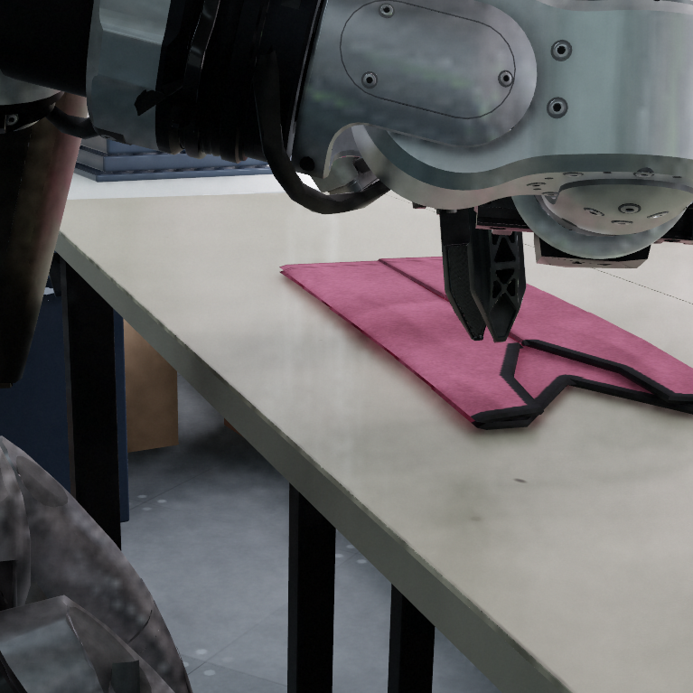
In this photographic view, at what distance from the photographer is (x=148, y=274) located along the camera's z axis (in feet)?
3.481

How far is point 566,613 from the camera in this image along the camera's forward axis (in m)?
0.484

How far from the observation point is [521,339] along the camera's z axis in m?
0.846

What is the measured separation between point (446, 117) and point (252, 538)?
87.94 inches

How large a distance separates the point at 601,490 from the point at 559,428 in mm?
92

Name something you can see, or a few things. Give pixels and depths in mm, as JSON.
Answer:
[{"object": "pink garment", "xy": [546, 363], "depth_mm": 806}]

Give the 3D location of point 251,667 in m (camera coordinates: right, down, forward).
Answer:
(-0.148, 0.499, 2.021)

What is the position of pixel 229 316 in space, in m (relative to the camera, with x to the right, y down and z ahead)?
(-0.082, -0.021, 0.927)

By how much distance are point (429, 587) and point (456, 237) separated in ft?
0.829

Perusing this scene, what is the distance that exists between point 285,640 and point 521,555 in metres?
1.633

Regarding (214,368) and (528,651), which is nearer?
(528,651)

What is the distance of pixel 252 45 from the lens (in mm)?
325

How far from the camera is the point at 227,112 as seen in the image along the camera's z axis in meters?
0.333

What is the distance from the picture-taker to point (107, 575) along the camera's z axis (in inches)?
34.44

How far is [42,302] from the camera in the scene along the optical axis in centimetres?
238.9

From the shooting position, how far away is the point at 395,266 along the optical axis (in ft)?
3.509

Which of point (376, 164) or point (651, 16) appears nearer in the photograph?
point (651, 16)

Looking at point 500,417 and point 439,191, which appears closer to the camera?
point 439,191
